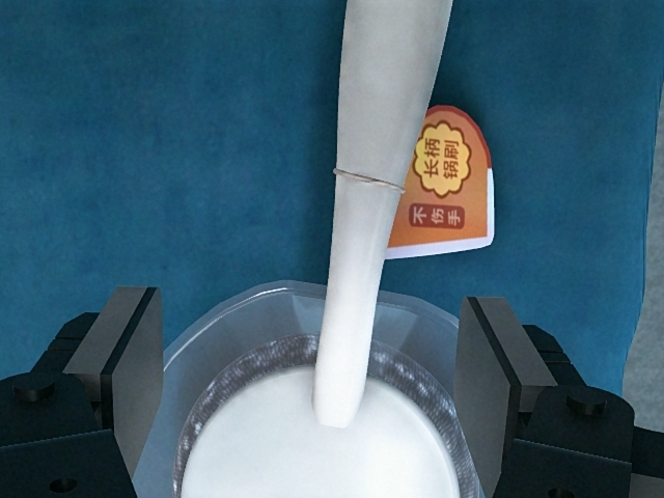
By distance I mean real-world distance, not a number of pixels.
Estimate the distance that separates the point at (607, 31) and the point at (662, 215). The vector from the point at (607, 31) to the point at (662, 215) has a length of 84.9 cm.
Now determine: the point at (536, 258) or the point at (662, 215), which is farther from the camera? Comparing the point at (536, 258) with the point at (662, 215), the object at greater depth is the point at (662, 215).
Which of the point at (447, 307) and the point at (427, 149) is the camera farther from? Checking the point at (447, 307) against the point at (427, 149), the farther from the camera turns out to be the point at (447, 307).
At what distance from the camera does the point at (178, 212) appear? The point at (178, 212) is at a depth of 23.7 cm.
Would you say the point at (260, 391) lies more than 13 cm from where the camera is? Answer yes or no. Yes.
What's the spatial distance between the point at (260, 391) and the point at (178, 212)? The real-world distance between the point at (260, 391) and the point at (178, 212) is approximately 5.6 cm.
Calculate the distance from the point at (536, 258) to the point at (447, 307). The vector from the point at (536, 258) to the point at (447, 307) has a length of 2.8 cm.
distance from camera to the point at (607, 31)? The point at (607, 31) has a depth from the camera of 22.3 cm.
